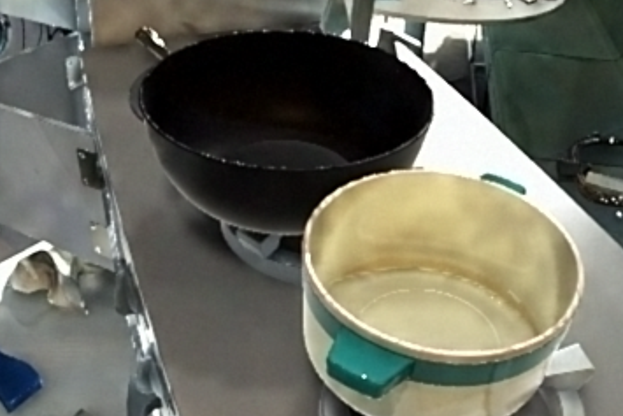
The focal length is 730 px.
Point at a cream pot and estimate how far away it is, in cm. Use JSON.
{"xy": [399, 306], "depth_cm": 36.3}
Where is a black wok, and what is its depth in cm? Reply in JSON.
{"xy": [227, 153], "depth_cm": 47.0}
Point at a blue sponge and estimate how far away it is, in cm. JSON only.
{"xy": [18, 376], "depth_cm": 85.9}
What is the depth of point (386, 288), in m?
0.374
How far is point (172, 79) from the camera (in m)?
0.450
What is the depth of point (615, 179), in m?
1.839
